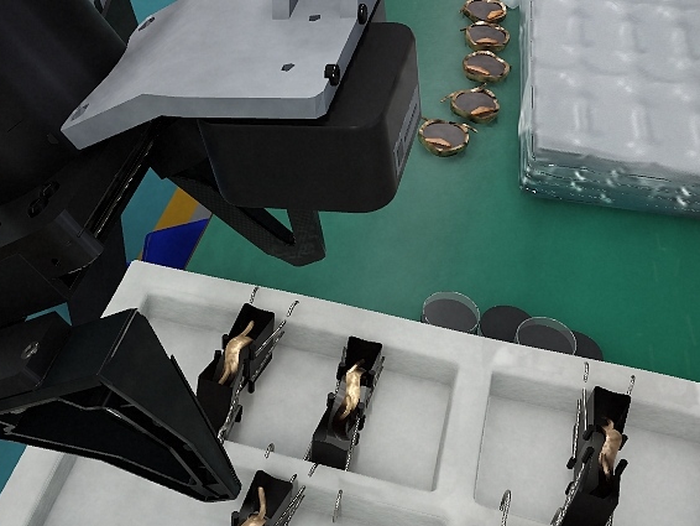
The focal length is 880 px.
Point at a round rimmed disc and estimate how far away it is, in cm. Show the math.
Location: (473, 64)
Endpoints: (462, 66), (512, 66)
Span in the image = 512 - 462 = 50 px
Actual span ≈ 4.5 cm
Depth = focal length × actual span / span in the image = 880 × 4.5 / 50 = 79.2 cm
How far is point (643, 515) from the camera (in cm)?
49.4
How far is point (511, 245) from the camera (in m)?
0.66
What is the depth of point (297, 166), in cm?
18.7
